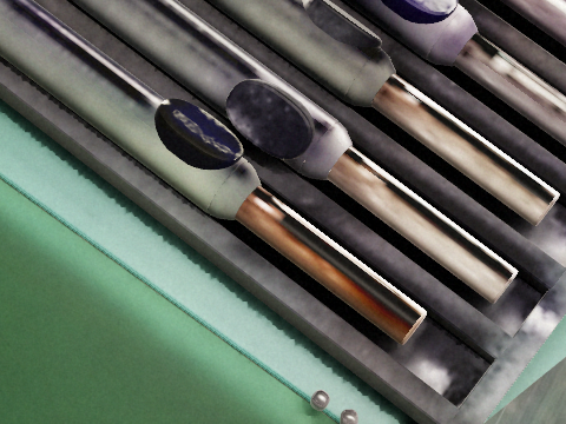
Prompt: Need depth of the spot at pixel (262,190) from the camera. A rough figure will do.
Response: Roughly 59 centimetres.

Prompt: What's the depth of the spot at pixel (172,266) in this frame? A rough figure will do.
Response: Roughly 61 centimetres.

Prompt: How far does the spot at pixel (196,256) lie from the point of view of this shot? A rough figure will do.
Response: Roughly 62 centimetres.

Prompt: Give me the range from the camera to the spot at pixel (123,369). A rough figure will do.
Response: Roughly 60 centimetres.

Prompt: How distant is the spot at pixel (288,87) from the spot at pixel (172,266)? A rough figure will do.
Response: Roughly 9 centimetres.

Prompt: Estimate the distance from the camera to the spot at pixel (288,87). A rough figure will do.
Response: Roughly 60 centimetres.

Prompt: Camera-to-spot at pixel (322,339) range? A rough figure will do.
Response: Roughly 59 centimetres.

